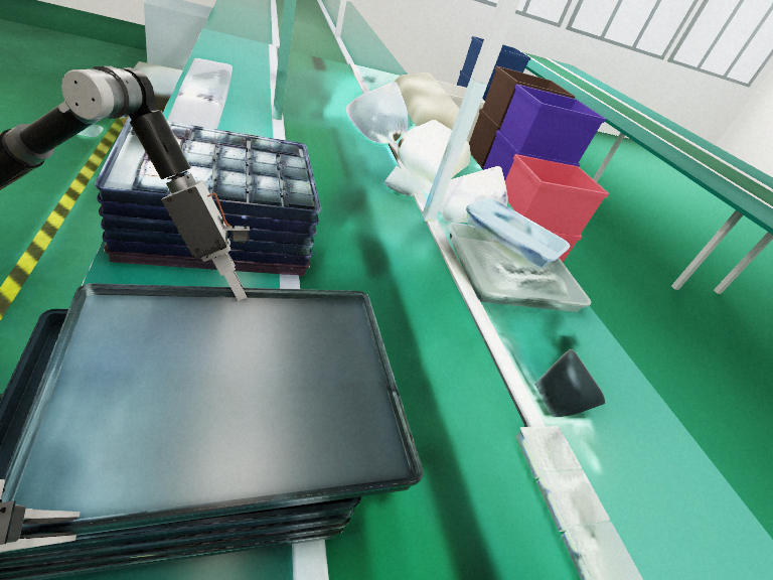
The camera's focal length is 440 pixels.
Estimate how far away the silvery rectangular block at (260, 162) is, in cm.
98.3
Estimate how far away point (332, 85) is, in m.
2.276
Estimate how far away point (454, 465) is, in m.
0.755
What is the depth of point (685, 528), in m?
0.772
